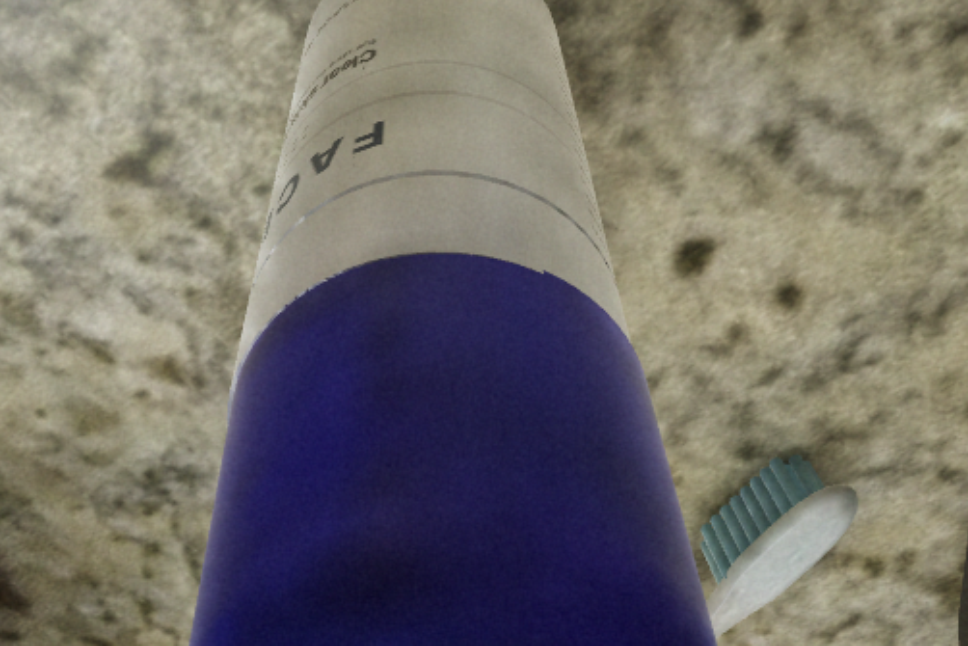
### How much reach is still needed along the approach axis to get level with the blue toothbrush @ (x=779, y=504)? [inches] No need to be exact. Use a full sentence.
The blue toothbrush @ (x=779, y=504) lies ahead of the gripper tips, along the gripper axis, by 4 in.

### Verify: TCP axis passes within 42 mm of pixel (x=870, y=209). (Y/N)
N

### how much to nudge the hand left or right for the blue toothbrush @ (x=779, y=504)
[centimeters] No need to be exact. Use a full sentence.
Lining my fingers up with the blue toothbrush @ (x=779, y=504) takes a sideways move of 6 cm right.

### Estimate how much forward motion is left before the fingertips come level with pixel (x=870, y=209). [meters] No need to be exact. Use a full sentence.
Projected onto the approach axis, the distance from the fingertips to pixel (x=870, y=209) comes to 0.09 m.

